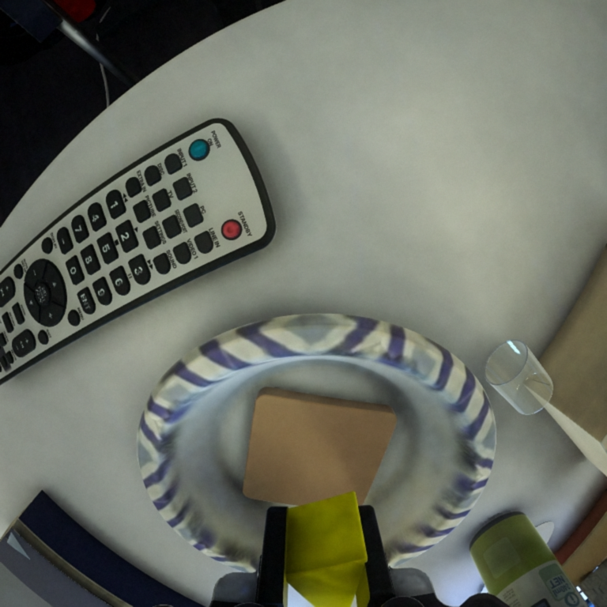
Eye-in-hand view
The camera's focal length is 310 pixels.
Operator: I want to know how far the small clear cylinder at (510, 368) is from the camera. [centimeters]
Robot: 13.1 centimeters
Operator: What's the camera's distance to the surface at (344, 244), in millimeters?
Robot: 121 millimeters
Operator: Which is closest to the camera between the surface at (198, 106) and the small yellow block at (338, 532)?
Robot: The small yellow block at (338, 532)
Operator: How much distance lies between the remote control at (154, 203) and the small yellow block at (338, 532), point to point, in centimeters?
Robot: 12.2 centimeters
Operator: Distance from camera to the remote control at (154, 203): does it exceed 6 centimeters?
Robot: Yep
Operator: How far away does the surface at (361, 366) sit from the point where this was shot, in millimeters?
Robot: 126 millimeters
